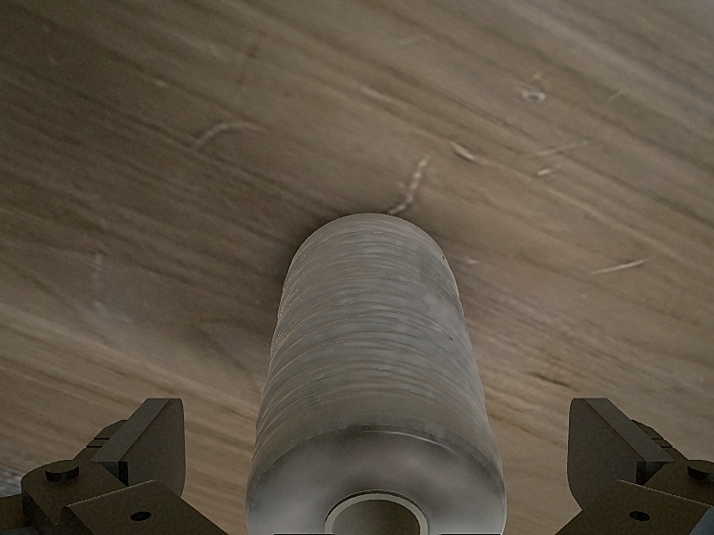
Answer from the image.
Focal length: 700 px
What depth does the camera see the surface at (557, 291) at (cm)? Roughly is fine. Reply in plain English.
Relative to the camera, the surface at (557, 291) sits at a depth of 23 cm.

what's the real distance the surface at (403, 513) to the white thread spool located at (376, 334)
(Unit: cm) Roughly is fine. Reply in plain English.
Measured in 3D, the distance from the surface at (403, 513) to the white thread spool located at (376, 334) is 4 cm.

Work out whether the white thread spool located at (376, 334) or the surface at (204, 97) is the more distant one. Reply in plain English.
Comparing how far the white thread spool located at (376, 334) and the surface at (204, 97) are from the camera, the farther is the surface at (204, 97).

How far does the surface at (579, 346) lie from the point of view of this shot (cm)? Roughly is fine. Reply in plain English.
Looking through the camera, the surface at (579, 346) is about 24 cm away.

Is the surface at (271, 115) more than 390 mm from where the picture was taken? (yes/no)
no

